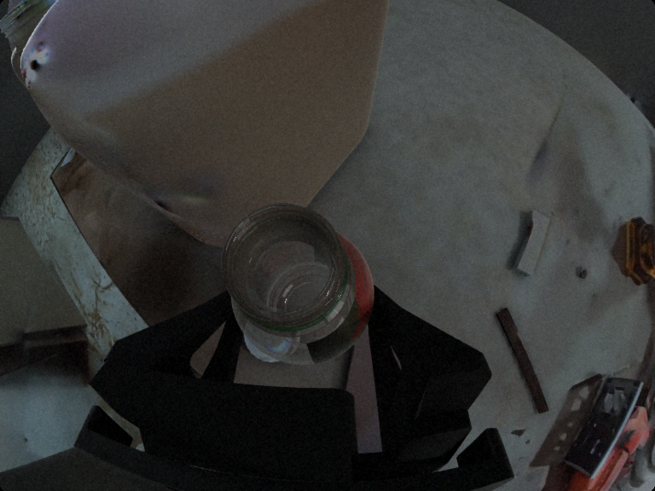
Tell me the distance from the viewpoint to the dark reddish-brown flat bar @ <511, 334>. Use inches.
Answer:
approx. 10.7 in
which is nearer, the spot at <170, 140> or the white angular block @ <533, 244>
Answer:
the spot at <170, 140>
I need to know which is nearer the camera, the clear plastic bottle @ <281, 309> or the spot at <218, 147>.
Answer:
the spot at <218, 147>
Estimate how far from the lens the spot at <286, 89> is. Use inches.
Answer:
approx. 5.5 in
What's the depth of the spot at <345, 118> in this frame (inches)?
Answer:
approx. 9.5 in
Work out which of the spot at <100, 120> and the spot at <181, 5> is closer to the camera.
Answer:
the spot at <181, 5>
